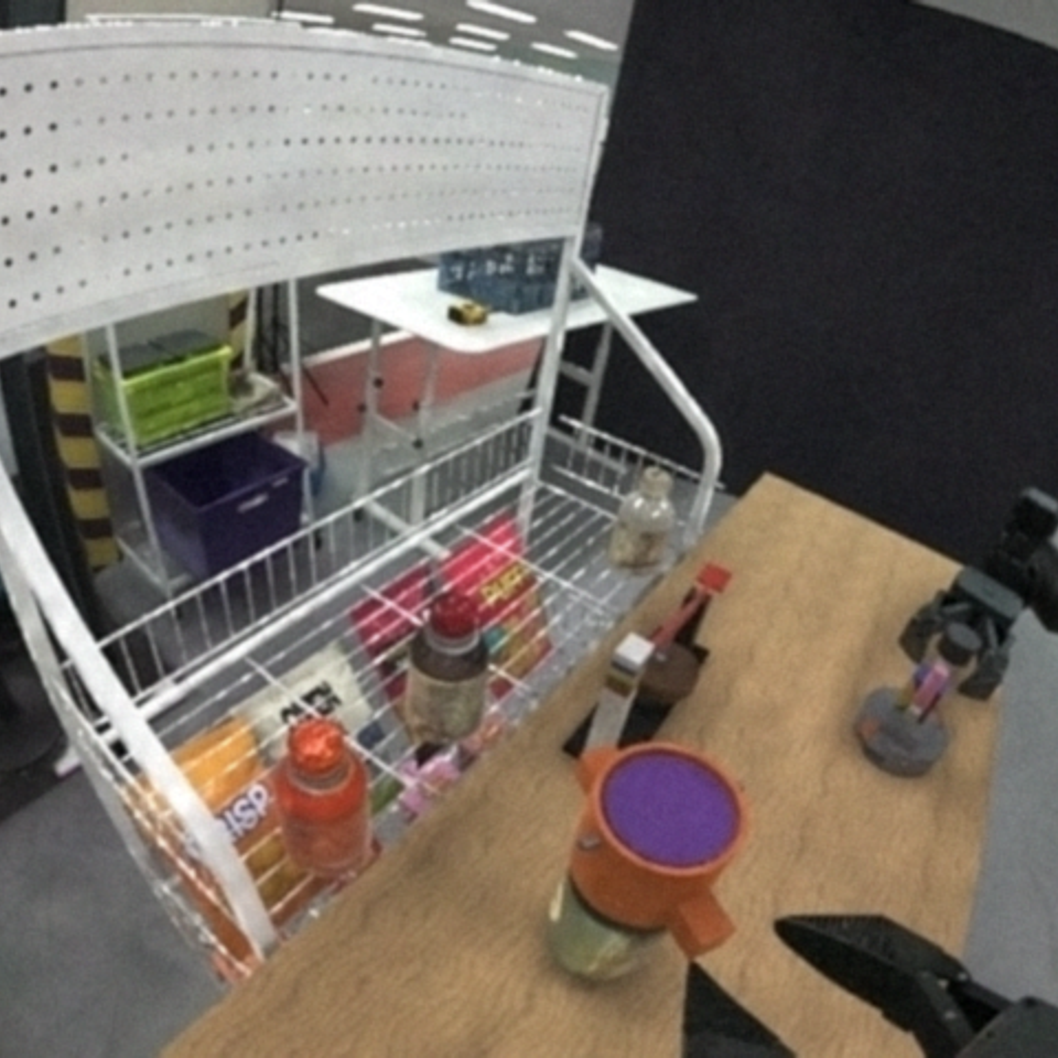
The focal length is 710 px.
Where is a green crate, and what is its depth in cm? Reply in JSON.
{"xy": [190, 380], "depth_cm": 159.7}
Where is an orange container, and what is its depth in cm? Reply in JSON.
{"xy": [653, 884], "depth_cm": 27.6}
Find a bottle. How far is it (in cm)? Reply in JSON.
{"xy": [457, 715], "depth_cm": 54.8}
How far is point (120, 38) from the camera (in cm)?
27.4
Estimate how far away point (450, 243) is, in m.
0.619
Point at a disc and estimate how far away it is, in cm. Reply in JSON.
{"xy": [642, 812], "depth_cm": 29.7}
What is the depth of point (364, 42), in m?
0.424
